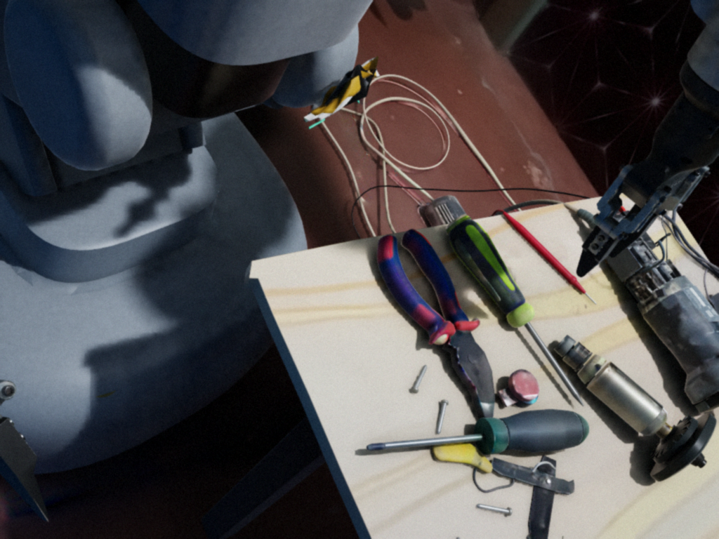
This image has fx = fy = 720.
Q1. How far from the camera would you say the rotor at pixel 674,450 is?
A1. Its depth is about 657 millimeters.

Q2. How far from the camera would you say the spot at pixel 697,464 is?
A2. Its depth is about 670 millimeters.

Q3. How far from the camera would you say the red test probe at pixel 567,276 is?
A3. Its depth is about 777 millimeters.

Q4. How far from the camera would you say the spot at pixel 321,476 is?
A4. Its depth is about 1090 millimeters.

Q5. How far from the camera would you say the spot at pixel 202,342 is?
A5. Its depth is about 841 millimeters.

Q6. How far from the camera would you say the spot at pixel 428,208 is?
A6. Its depth is about 1444 millimeters.

